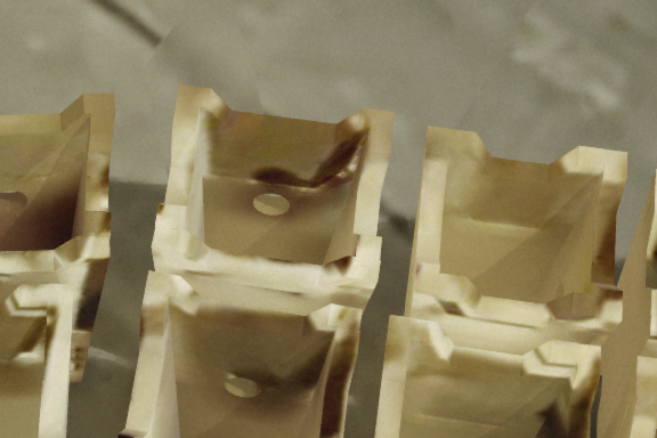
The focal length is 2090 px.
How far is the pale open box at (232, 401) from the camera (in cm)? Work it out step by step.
Real size ≈ 8.5 cm
Edge pixels: (133, 384), (344, 422)
Size in pixels = √((344 - 133)² + (422 - 384)²) = 214 px
Depth = focal length × real size / size in pixels = 2090 × 8.5 / 214 = 83.0 cm
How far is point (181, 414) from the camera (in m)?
0.923
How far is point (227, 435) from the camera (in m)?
0.933
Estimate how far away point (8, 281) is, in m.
0.857
